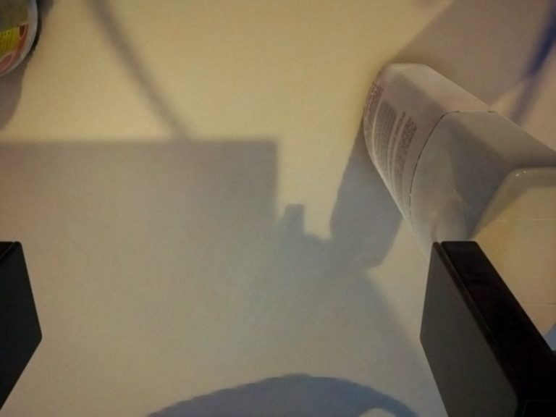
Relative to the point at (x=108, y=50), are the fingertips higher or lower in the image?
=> In the image, the fingertips appear lower than the point at (x=108, y=50).
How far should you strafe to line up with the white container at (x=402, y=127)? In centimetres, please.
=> 4.8 cm to the right, more or less.
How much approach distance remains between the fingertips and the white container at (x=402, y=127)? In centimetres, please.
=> 7.9 cm in the pointing direction.
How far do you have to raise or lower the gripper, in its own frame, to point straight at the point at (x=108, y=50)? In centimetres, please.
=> The gripper's vertical error to the point at (x=108, y=50), expressed in its own frame, is 1.9 cm up.
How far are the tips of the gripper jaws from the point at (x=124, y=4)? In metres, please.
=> The fingertips are 0.141 m from the point at (x=124, y=4).
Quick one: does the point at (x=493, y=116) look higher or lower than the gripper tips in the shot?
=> In the shot, the point at (x=493, y=116) appears higher than the gripper tips.
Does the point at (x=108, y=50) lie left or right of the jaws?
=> That's left.
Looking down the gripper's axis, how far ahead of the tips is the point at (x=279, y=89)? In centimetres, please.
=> Looks like 13.0 cm.
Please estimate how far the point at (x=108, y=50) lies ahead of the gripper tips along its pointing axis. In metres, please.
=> 0.127 m forward.
